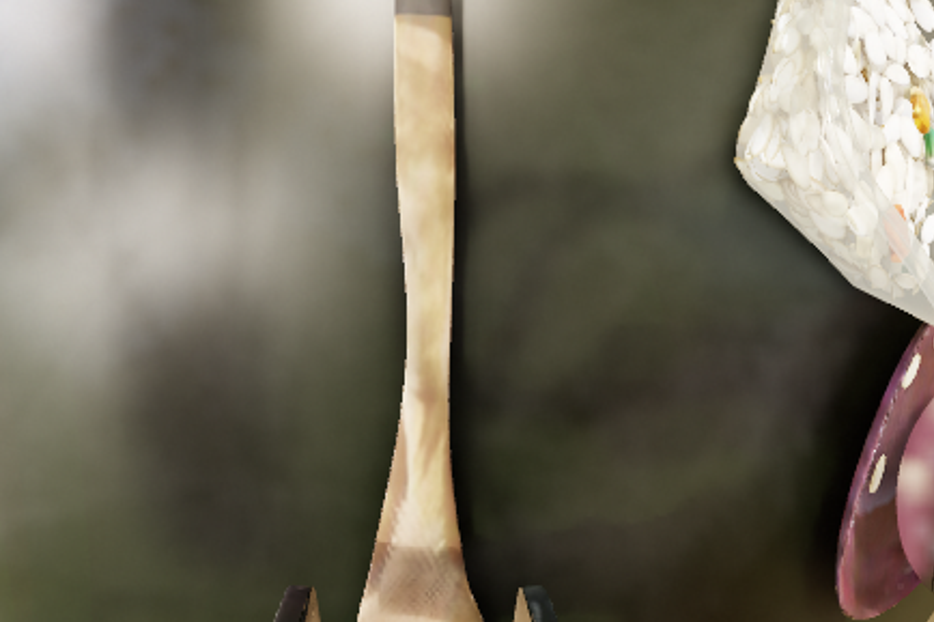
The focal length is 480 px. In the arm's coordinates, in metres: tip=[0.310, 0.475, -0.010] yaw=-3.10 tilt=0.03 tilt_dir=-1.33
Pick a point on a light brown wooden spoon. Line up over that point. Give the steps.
Light brown wooden spoon: pixel (425, 603)
Where the gripper would land: (415, 556)
Gap right in the image: about 0.003 m
Gap up in the image: about -0.025 m
Image right, in the arm's axes = (cos(yaw), sin(yaw)) = (cos(-3.10), sin(-3.10)) = (-0.999, -0.042)
Image up, in the arm's axes = (-sin(yaw), cos(yaw)) = (0.042, -0.999)
Move = gap right * image right + gap up * image up = 0.003 * (-0.999, -0.042) + (-0.025) * (0.042, -0.999) = (-0.004, 0.025) m
Target = tip + move = (0.310, 0.475) + (-0.004, 0.025) = (0.306, 0.500) m
Distance to move = sqrt((-0.004)^2 + 0.025^2) = 0.025 m
Lined up already (within 0.02 m)? 0.025 >= 0.02, so no
